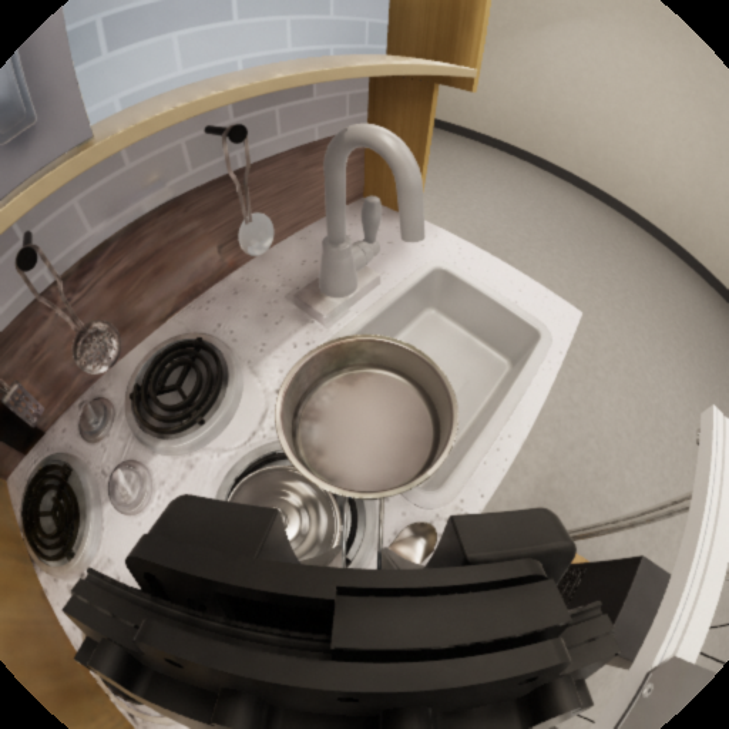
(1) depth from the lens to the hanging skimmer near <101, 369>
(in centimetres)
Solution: 22.9 centimetres
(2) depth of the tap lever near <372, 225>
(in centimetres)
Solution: 31.5 centimetres
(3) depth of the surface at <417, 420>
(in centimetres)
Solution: 19.4 centimetres
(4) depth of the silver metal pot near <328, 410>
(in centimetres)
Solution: 19.7 centimetres
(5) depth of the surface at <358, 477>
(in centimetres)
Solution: 17.3 centimetres
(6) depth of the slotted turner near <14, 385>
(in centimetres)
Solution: 16.5 centimetres
